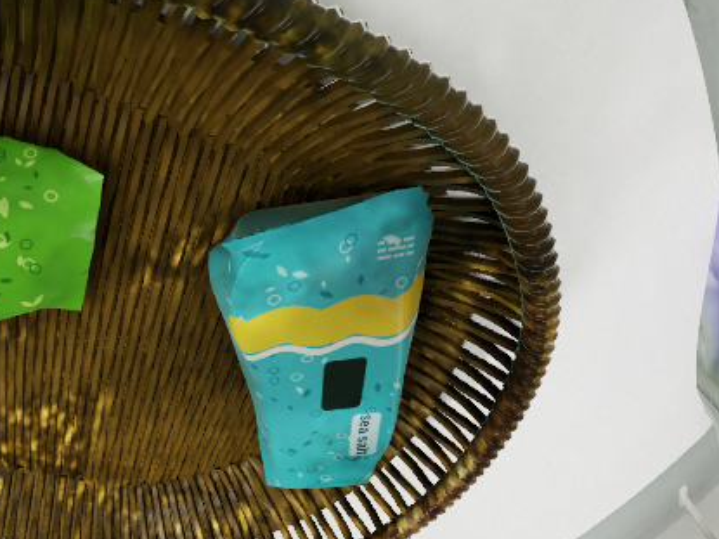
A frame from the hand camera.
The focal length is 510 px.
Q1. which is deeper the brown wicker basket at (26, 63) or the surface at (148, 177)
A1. The surface at (148, 177)

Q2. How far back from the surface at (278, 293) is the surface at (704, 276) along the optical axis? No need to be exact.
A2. 13 centimeters

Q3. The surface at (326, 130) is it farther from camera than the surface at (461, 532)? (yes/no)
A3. No

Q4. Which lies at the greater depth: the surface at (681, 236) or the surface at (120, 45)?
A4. The surface at (681, 236)

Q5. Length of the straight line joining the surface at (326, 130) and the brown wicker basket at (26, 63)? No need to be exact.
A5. 7 centimeters

